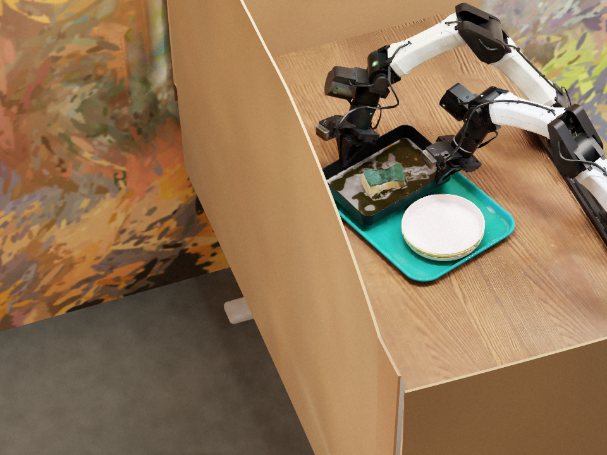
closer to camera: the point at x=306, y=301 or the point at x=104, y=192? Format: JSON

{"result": "point at x=306, y=301"}

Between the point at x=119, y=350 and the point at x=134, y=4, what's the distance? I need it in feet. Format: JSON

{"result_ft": 3.3}

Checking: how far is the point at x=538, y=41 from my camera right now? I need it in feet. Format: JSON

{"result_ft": 16.6}

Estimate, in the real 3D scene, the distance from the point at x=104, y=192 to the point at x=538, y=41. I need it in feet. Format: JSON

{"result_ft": 4.0}

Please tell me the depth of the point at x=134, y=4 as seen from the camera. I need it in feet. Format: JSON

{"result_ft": 14.7}

